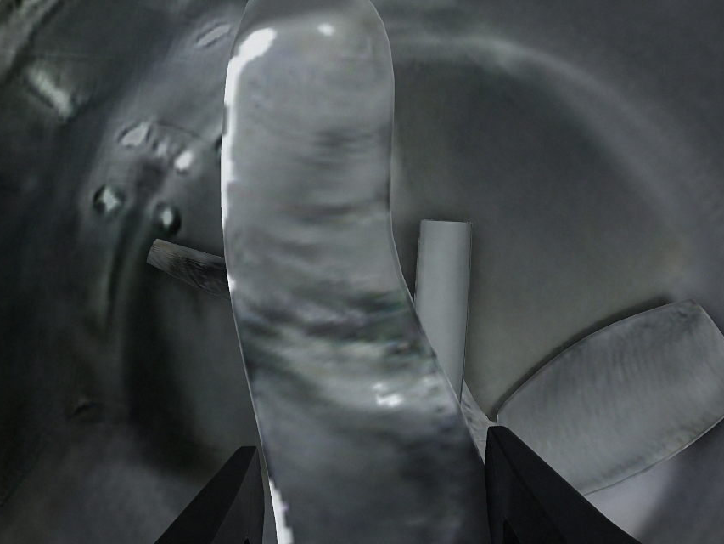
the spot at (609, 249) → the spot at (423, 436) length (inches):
5
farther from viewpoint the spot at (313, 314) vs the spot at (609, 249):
spot at (609, 249)
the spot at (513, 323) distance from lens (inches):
9
